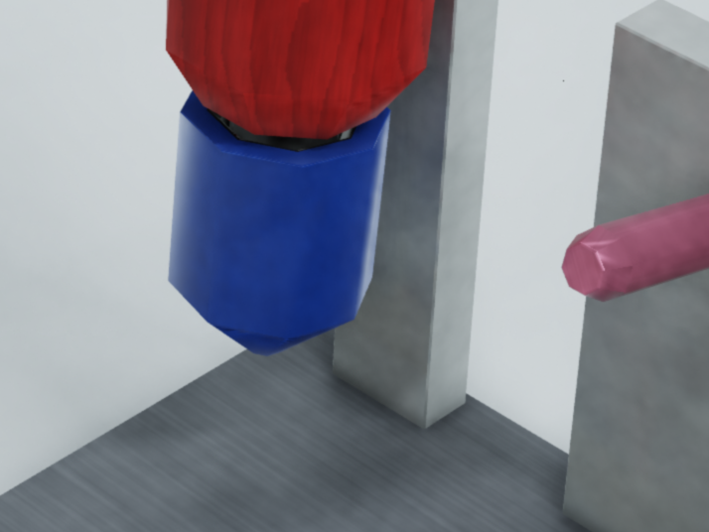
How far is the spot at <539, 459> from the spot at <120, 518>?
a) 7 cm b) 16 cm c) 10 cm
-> a
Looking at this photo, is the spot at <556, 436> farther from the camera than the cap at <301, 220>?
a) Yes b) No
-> a
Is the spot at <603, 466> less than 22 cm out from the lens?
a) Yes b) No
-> b
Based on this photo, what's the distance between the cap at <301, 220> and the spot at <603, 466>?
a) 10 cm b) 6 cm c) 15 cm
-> b
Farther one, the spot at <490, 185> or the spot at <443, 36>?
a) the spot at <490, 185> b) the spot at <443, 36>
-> a
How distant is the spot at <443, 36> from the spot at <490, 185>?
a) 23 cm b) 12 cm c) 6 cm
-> b
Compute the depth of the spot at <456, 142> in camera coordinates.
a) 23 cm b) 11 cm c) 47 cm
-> c
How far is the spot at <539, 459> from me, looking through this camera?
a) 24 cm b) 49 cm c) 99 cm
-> b
